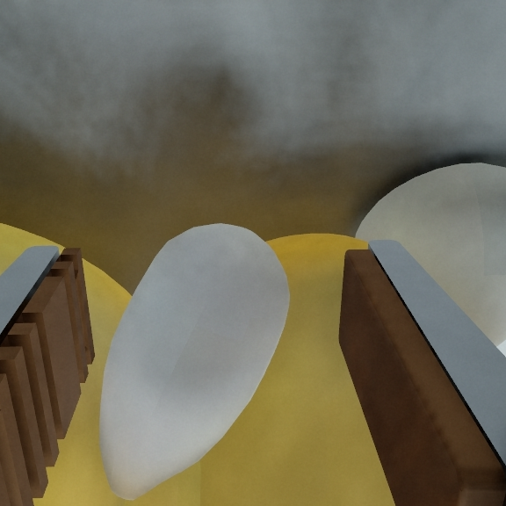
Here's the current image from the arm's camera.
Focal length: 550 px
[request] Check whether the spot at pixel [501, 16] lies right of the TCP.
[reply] Yes.
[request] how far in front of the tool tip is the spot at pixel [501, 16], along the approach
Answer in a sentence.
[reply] Along the tool axis, the spot at pixel [501, 16] sits beyond the tool tip by 1.7 cm.
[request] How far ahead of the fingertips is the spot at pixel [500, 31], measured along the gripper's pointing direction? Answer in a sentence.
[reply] Along the tool axis, the spot at pixel [500, 31] sits beyond the tool tip by 1.9 cm.
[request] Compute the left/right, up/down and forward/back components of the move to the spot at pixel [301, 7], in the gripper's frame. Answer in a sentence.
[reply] Move the gripper 1.2 cm right, 3.5 cm up and 1.6 cm forward.
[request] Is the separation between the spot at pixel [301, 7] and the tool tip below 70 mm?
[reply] Yes.
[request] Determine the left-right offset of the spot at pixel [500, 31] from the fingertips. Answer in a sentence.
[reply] The sideways correction needed to align the end effector with the spot at pixel [500, 31] is 4.1 cm right.
